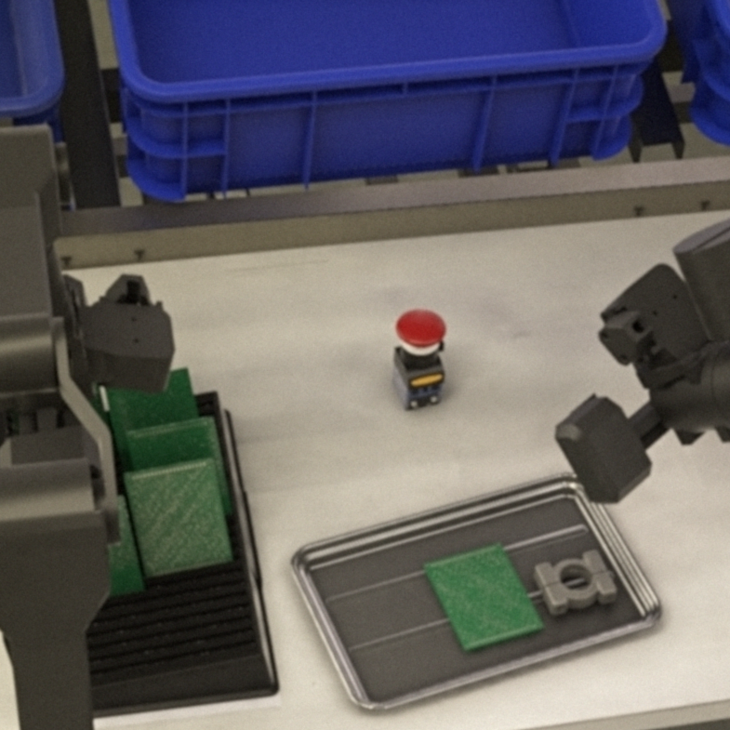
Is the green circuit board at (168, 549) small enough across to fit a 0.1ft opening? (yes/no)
No.
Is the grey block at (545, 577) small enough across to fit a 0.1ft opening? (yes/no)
No.
